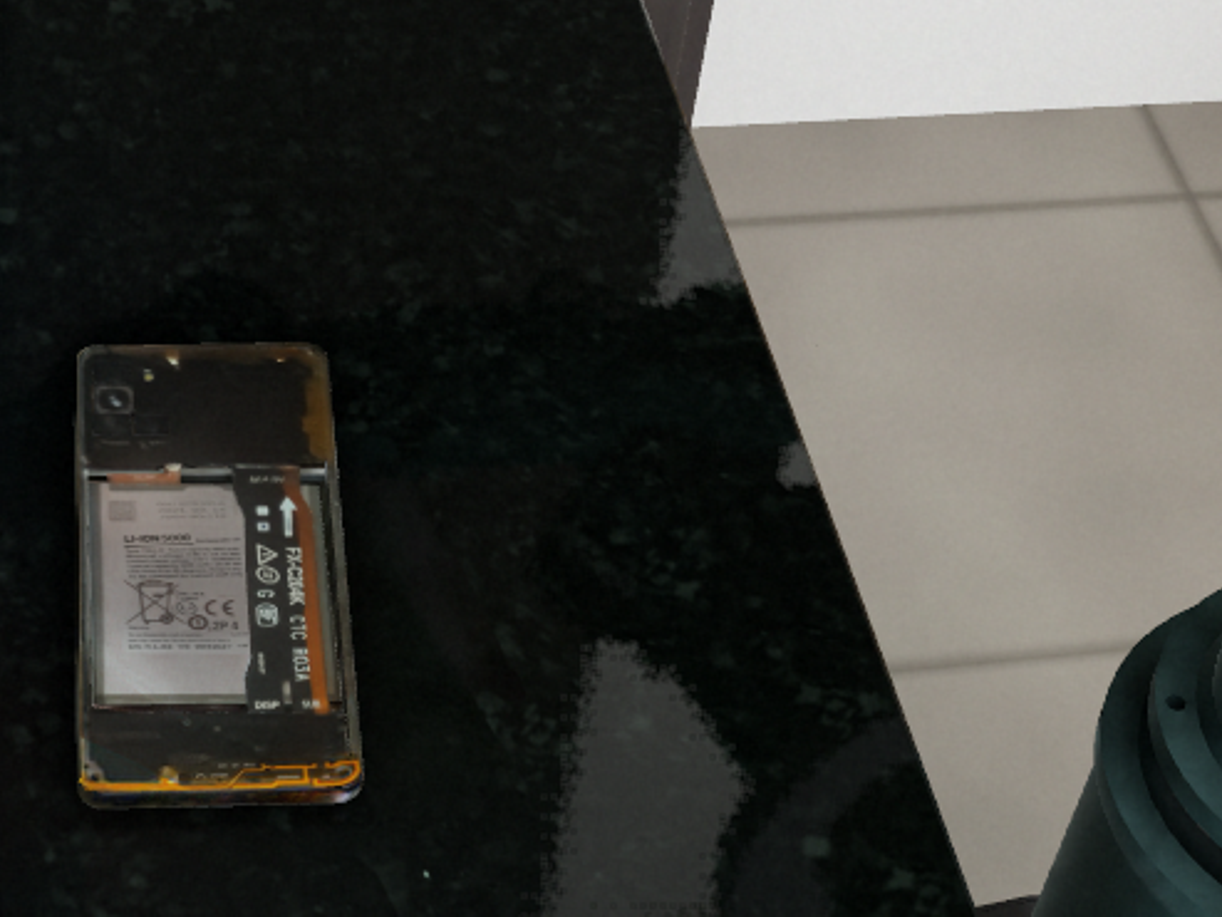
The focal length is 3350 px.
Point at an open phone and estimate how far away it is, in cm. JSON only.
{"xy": [286, 417], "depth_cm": 92.5}
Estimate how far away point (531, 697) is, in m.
0.873
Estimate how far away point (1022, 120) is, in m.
2.403
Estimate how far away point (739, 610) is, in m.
0.905
